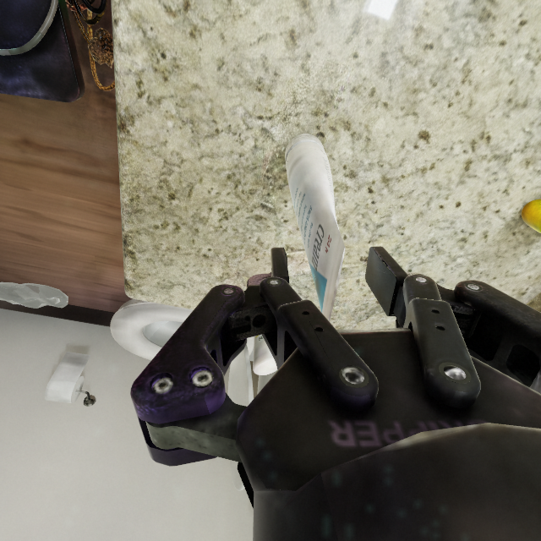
What distance separates the point at (447, 357) from the camera?
8.0cm.

How far away does the point at (333, 528) sit from the point where this was shot?
4.0cm.

what depth is the point at (511, 229) at
34.9cm.

how far away is the point at (532, 330) from the camera in this shot
9.8cm.

Please report the distance between the lens and the point at (113, 527).
107.4cm.

